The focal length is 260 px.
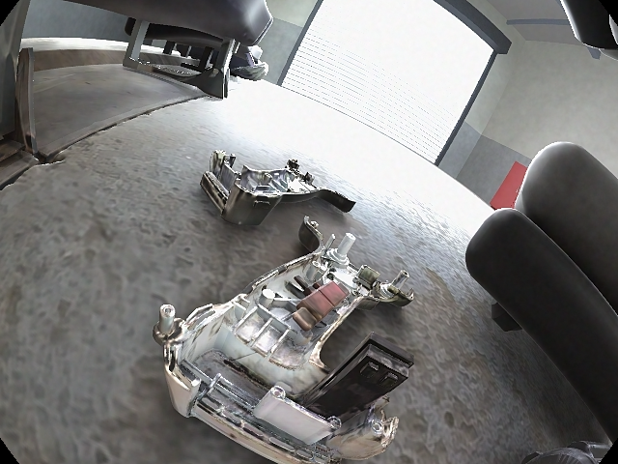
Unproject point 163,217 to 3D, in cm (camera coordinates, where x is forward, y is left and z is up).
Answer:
(15.2, 9.7, 0.9)

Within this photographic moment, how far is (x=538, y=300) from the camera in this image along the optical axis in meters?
0.128

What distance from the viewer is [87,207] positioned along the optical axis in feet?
0.400

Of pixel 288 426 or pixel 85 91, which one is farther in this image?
pixel 85 91

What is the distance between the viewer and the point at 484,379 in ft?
0.481

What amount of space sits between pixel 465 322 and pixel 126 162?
13.80 inches

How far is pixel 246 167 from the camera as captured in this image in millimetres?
203

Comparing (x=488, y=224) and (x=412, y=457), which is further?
(x=488, y=224)

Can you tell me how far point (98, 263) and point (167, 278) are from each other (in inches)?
1.59

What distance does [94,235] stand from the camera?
4.35 inches

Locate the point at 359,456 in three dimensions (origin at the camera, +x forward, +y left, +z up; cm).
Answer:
(6.2, -1.7, -7.6)

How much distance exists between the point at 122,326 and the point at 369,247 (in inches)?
8.44

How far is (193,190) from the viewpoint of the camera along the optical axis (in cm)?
19.4

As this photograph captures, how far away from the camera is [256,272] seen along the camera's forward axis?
0.152 meters

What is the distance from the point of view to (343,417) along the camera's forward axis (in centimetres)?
7.5

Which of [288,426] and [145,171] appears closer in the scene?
[288,426]

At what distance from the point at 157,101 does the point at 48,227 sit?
0.393m
